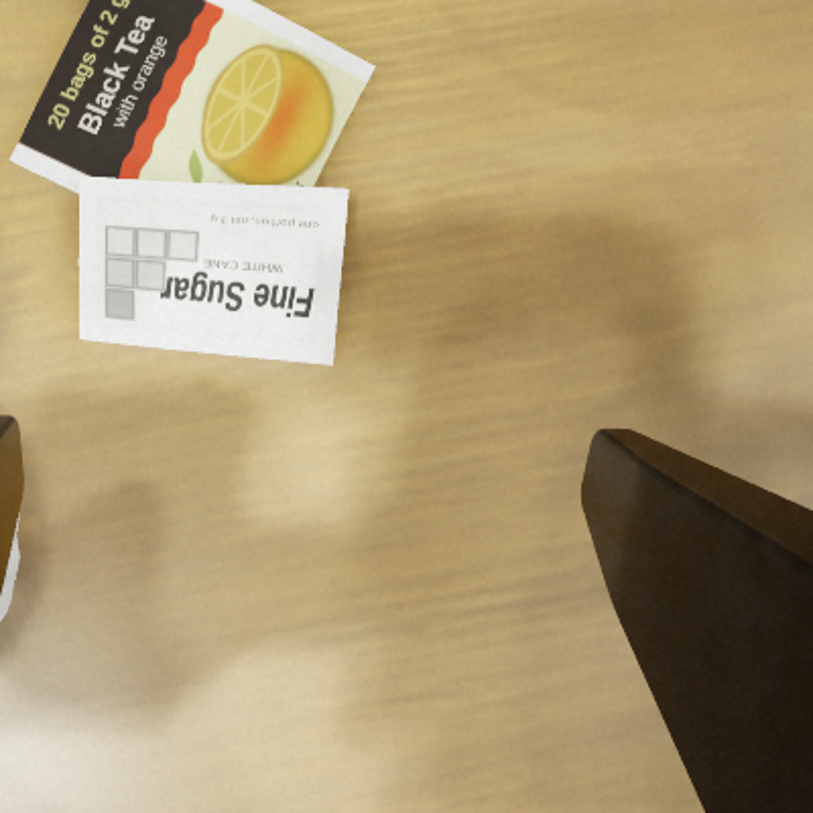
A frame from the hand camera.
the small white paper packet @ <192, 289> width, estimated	36 millimetres
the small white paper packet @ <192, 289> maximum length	56 millimetres
